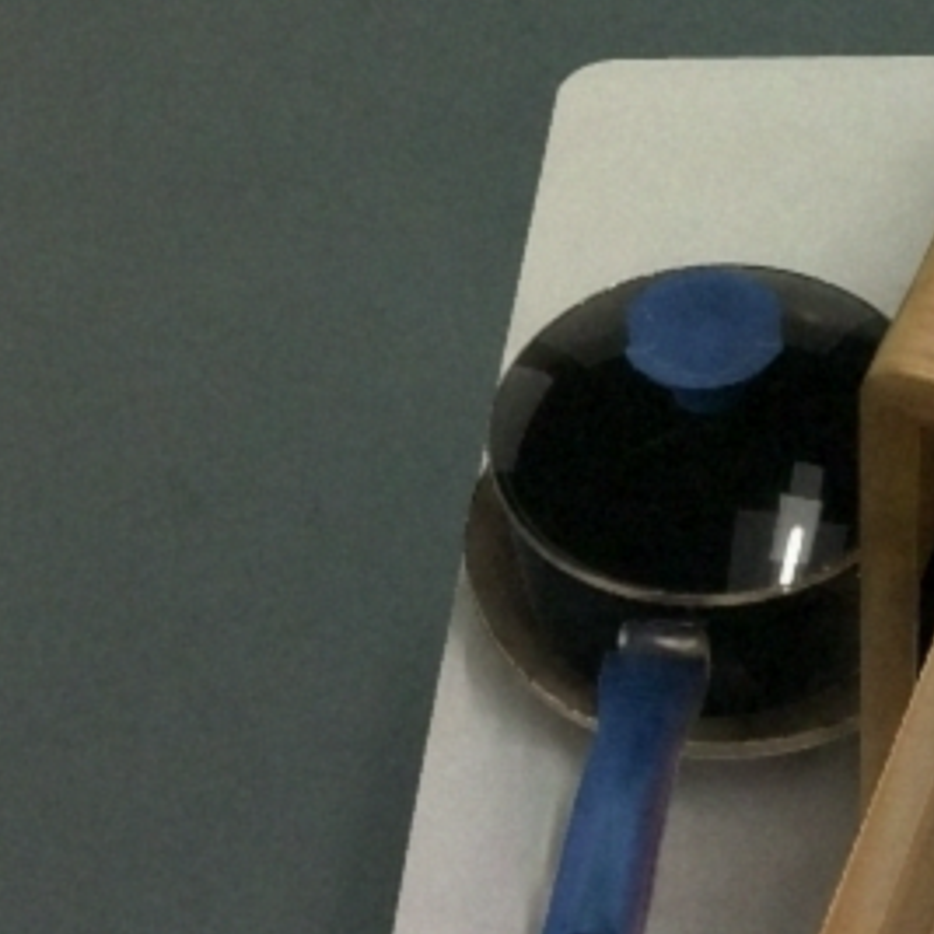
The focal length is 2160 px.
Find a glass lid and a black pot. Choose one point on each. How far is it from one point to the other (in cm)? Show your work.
Glass lid: pixel (708, 425), depth ≈ 79.8 cm
Black pot: pixel (662, 662), depth ≈ 74.9 cm
Gap in the image plane ≈ 8.1 cm
Depth gap = 79.8 − 74.9 = 4.9 cm
Total distance = √(gap in the image plane² + depth gap²) = √(8.1² + 4.9²) = 9.5 cm
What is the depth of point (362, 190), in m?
2.27
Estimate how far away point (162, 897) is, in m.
1.66
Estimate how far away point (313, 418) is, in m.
2.03
